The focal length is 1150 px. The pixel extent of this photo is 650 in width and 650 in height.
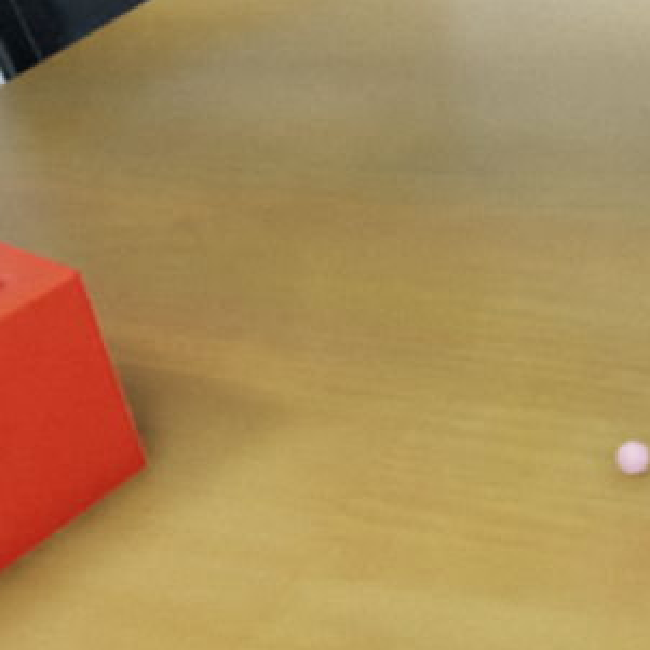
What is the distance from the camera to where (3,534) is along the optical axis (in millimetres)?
259

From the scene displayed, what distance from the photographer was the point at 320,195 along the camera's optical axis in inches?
15.99

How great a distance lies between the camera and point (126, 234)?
406 mm

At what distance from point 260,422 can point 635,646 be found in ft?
0.393

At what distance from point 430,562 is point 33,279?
0.349ft

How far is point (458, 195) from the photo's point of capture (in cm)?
38.7

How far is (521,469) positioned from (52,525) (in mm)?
108

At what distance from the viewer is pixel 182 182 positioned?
17.21 inches

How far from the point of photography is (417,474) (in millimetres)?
264

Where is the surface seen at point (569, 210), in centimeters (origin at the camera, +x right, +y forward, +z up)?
(7.8, 36.3, 3.6)

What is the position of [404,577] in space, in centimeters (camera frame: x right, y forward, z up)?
(1.7, 23.5, -5.2)

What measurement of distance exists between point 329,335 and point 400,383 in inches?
1.37

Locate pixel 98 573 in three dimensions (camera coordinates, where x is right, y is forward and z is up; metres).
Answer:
(-0.049, 0.256, -0.055)

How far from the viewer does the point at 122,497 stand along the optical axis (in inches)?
10.93

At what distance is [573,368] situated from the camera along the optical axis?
288mm

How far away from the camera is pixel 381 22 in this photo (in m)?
0.565
